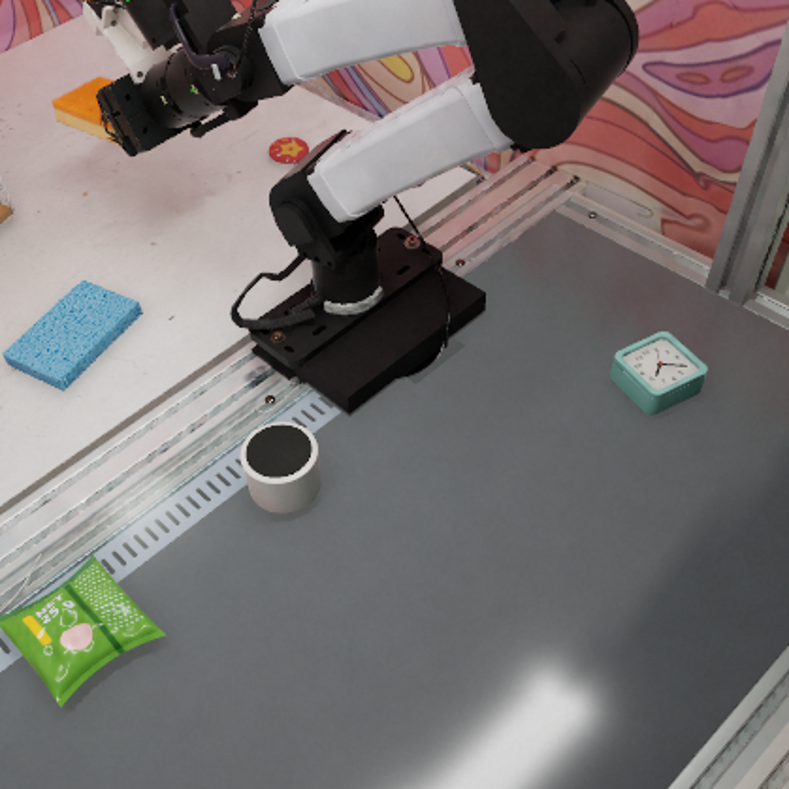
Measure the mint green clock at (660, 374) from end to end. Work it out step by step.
Actual size: about 6.5 cm
Edge pixels: (630, 344), (685, 399)
Apparent size = sqrt((685 - 630)^2 + (399 - 344)^2) = 78 px
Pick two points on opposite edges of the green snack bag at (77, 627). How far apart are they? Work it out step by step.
Actual size: about 8.4 cm
Edge pixels: (28, 661), (126, 594)
Apparent size = sqrt((126 - 28)^2 + (661 - 594)^2) = 119 px
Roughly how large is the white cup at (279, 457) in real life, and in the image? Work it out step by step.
Actual size: about 7.4 cm
Edge pixels: (271, 423), (293, 511)
Apparent size = sqrt((293 - 271)^2 + (511 - 423)^2) = 91 px
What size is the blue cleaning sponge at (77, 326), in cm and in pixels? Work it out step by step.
Actual size: about 12.1 cm
Edge pixels: (30, 375), (113, 291)
Apparent size = sqrt((113 - 30)^2 + (375 - 291)^2) = 118 px
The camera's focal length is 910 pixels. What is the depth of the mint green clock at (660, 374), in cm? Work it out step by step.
Distance = focal length * actual size / apparent size = 910 * 6.5 / 78 = 75.8 cm
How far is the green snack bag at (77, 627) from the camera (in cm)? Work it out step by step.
Distance = focal length * actual size / apparent size = 910 * 8.4 / 119 = 64.2 cm
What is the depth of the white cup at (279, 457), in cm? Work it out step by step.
Distance = focal length * actual size / apparent size = 910 * 7.4 / 91 = 74.0 cm
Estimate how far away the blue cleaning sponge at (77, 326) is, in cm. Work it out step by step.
Distance = focal length * actual size / apparent size = 910 * 12.1 / 118 = 93.3 cm
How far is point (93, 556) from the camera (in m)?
0.725
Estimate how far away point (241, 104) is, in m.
0.760
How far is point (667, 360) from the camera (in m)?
0.784
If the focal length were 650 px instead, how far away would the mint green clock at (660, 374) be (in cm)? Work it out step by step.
Distance = focal length * actual size / apparent size = 650 * 6.5 / 78 = 54.2 cm
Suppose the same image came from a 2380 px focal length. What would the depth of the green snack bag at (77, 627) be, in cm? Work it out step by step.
Distance = focal length * actual size / apparent size = 2380 * 8.4 / 119 = 168.0 cm
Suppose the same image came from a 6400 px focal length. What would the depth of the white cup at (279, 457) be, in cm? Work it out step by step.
Distance = focal length * actual size / apparent size = 6400 * 7.4 / 91 = 520.4 cm
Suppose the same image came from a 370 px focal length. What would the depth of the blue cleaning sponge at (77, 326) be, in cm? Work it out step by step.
Distance = focal length * actual size / apparent size = 370 * 12.1 / 118 = 37.9 cm
